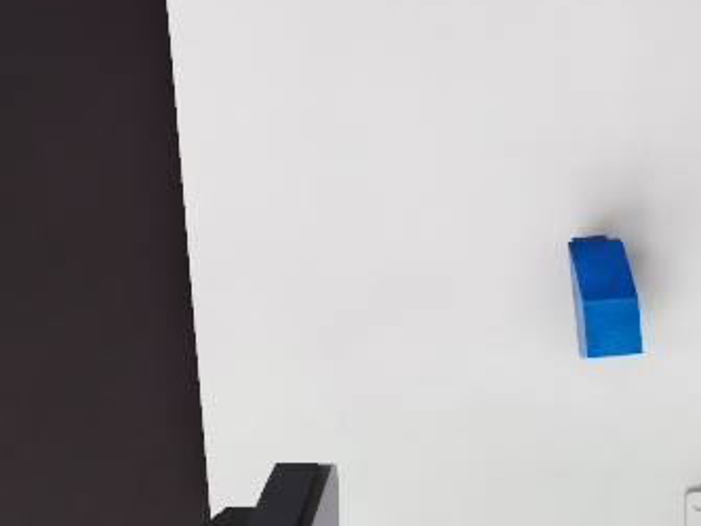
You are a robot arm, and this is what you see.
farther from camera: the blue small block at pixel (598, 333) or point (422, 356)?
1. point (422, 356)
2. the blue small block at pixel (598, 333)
1
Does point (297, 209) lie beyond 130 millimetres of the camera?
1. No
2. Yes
2
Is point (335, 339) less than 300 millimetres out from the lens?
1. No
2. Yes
2
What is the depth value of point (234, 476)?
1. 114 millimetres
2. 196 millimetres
2
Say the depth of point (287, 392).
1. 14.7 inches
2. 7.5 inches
2
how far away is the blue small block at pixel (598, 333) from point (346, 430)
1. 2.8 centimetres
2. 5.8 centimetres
2
